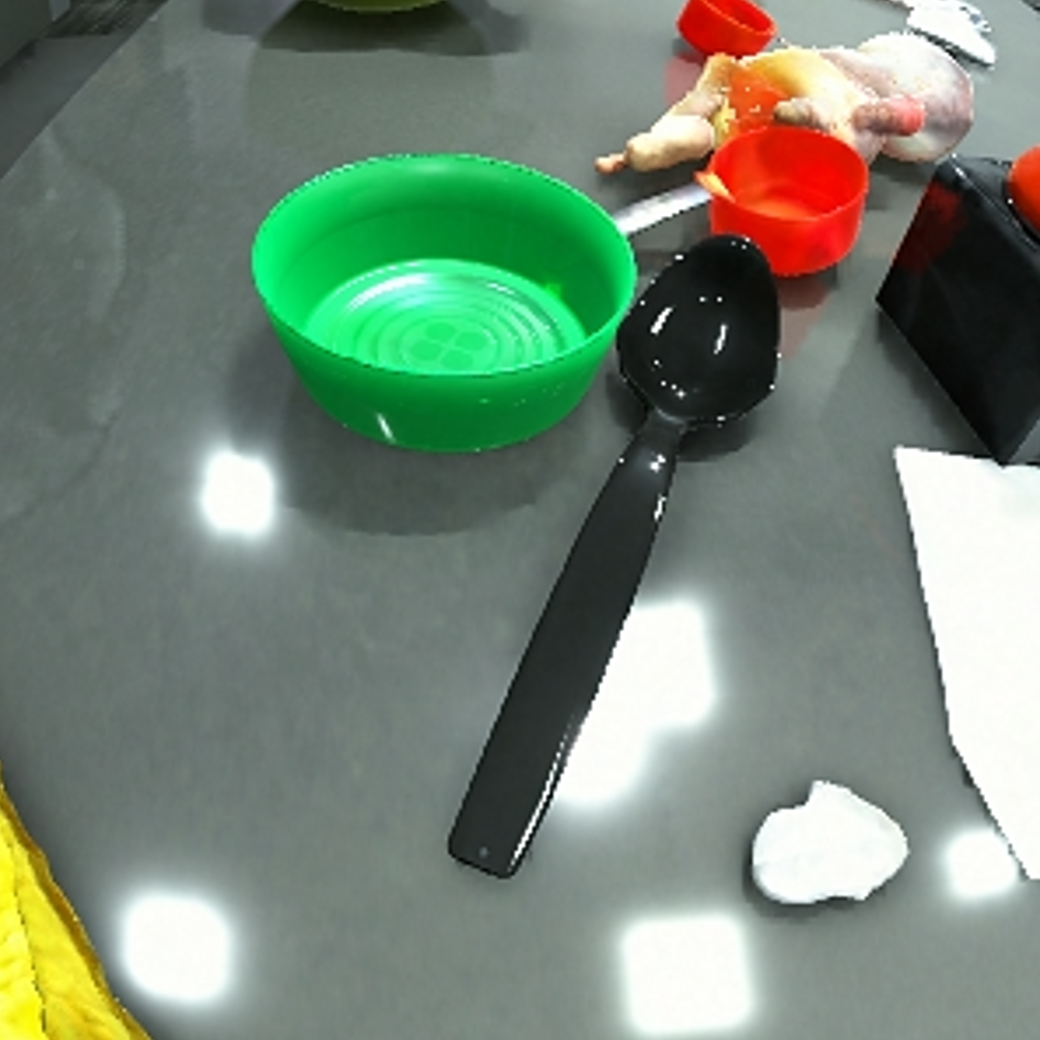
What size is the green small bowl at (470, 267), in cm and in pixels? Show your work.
Real size: about 11.9 cm
Edges: (263, 302), (629, 302)
Apparent size = 629 - 263 = 366 px
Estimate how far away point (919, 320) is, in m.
0.338
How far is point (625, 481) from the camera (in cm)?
23.6
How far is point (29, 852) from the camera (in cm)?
14.5
